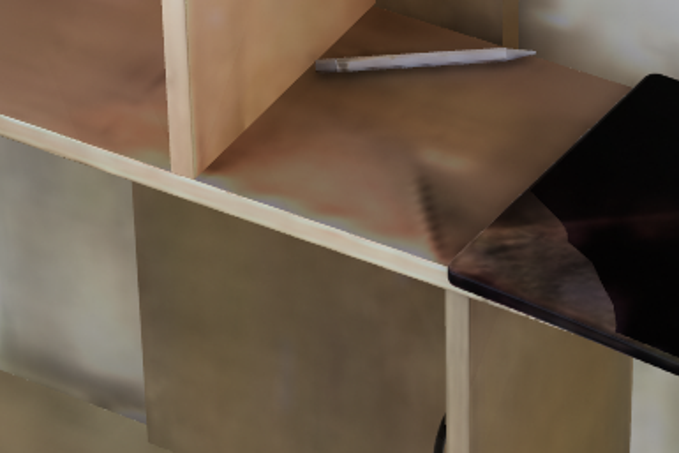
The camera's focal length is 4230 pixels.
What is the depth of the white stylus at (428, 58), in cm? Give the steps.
Actual size ≈ 14.4 cm
Edge pixels: (314, 66), (536, 52)
Size in pixels = √((536 − 314)² + (66 − 52)²) = 222 px
Depth = focal length × actual size ÷ size in pixels = 4230 × 14.4 ÷ 222 = 274.4 cm
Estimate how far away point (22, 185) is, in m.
3.173
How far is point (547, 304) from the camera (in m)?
2.525
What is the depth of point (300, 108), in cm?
271.3
